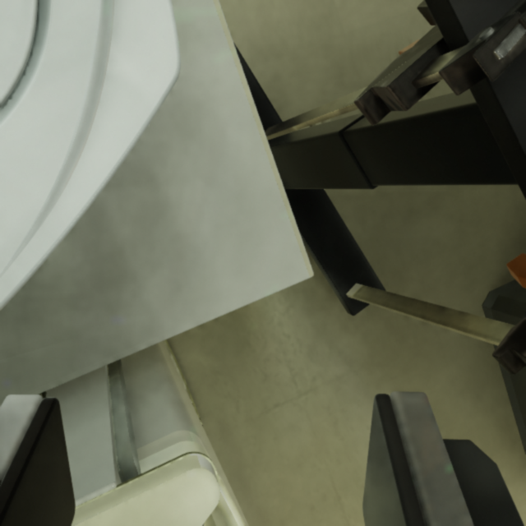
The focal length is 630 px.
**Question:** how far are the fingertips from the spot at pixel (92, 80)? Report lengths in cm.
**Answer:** It measures 8.9 centimeters.

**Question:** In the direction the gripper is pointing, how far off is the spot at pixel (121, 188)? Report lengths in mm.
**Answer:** Roughly 303 millimeters ahead of the tips.

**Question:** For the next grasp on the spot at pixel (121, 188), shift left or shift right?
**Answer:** The spot at pixel (121, 188)? left.

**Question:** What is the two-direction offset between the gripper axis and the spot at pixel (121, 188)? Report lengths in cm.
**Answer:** It's 8.2 centimeters to the left and 7.2 centimeters down.

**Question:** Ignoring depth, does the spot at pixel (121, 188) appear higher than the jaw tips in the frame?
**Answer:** Yes.

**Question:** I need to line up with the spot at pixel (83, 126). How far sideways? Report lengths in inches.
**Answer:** My estimate is 1.3 inches to the left.

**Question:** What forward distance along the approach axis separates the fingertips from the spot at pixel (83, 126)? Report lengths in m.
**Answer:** That'd be 0.071 meters.

